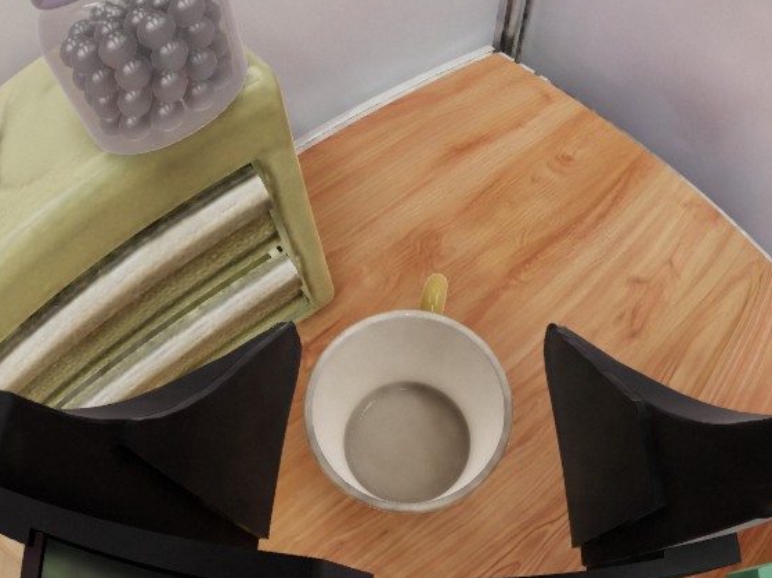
the depth at the mug? Answer in cm.
=> 24.4 cm
Depth reading at the small jar at (121, 78)? Answer in cm.
=> 8.4 cm
From this photo, how wide is the mug? Answer in cm.
=> 7.8 cm
What's the 3D distance the small jar at (121, 78) to the mug at (375, 440)? Answer in cm.
=> 21.2 cm
